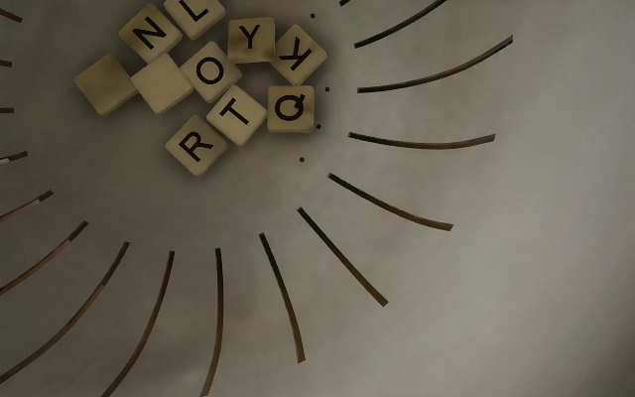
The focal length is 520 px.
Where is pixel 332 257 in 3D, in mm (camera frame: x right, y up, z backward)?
(6, -22, -193)

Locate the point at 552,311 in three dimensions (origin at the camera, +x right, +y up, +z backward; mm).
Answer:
(38, -18, -85)

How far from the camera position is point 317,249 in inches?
7.89

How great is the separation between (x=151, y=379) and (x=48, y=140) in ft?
0.38

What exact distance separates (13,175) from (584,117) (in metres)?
0.20

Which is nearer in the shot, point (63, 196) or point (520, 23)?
point (520, 23)

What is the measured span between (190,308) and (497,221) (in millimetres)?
120

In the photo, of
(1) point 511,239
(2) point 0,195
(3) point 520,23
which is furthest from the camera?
(2) point 0,195

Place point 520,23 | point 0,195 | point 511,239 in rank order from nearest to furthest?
point 511,239 → point 520,23 → point 0,195

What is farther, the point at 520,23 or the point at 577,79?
the point at 520,23

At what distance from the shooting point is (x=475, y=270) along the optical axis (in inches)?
4.54

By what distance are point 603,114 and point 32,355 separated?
0.17 metres

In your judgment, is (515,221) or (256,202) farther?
(256,202)

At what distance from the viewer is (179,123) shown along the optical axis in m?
0.22

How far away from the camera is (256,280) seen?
20.0 centimetres

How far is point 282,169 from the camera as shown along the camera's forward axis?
219 millimetres

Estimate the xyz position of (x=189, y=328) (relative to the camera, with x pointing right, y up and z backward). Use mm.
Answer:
(-45, -46, -185)

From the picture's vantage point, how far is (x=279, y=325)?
175 mm

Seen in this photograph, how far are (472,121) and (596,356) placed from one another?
0.10 m

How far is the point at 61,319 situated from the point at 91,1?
130mm

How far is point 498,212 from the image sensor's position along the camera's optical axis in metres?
0.12

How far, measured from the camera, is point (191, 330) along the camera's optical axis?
0.602 feet

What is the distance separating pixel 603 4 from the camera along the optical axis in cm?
11.0
